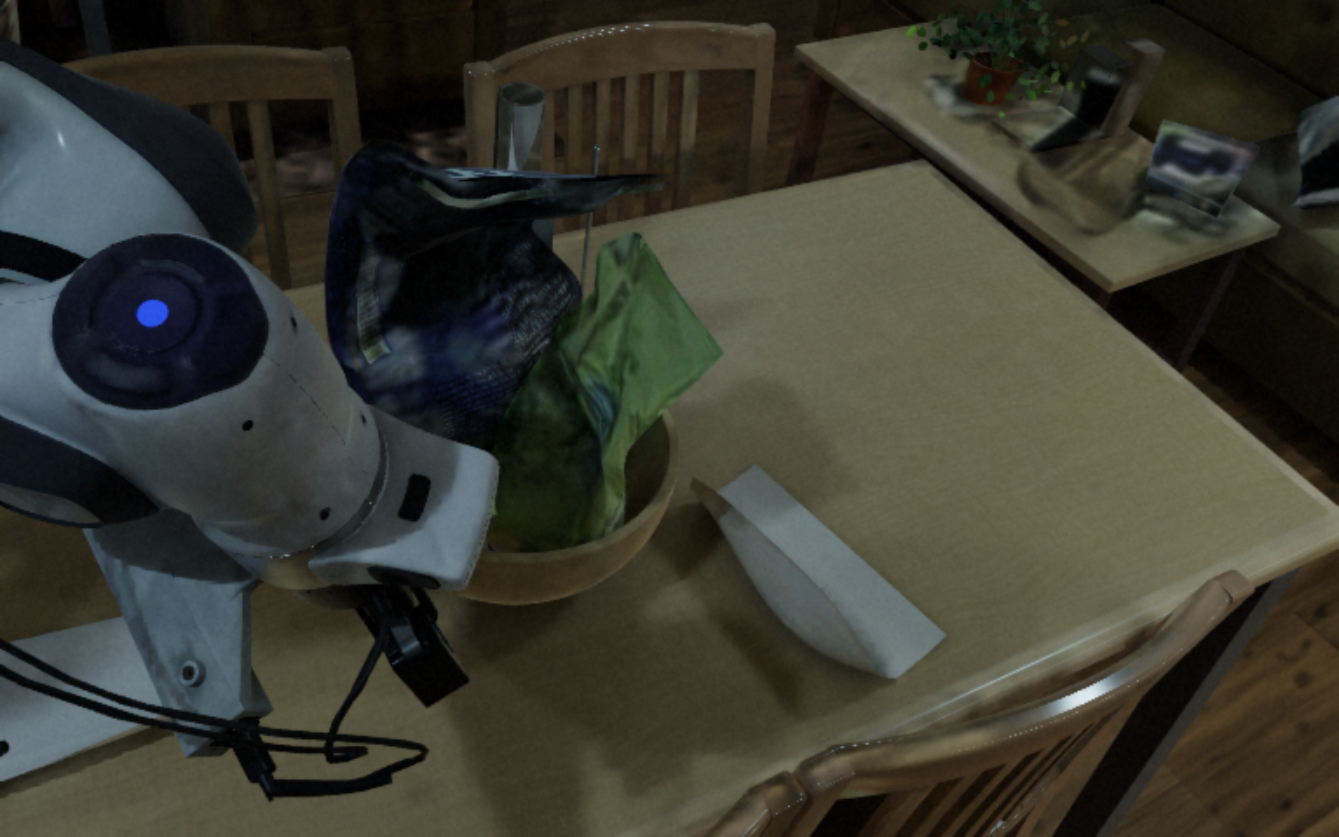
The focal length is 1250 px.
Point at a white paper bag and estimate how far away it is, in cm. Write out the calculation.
Pixel: (830, 619)
Edges: (695, 478), (908, 668)
Apparent size = √((908 − 695)² + (668 − 478)²) = 285 px
True size ≈ 25.2 cm
Distance = focal length × true size / apparent size = 1250 × 25.2 / 285 = 110.5 cm
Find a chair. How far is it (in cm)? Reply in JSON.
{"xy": [586, 58], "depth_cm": 167.8}
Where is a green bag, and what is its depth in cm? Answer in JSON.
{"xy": [626, 326], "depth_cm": 94.4}
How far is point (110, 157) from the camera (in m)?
0.506
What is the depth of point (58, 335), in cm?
43.0
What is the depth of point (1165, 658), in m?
0.996
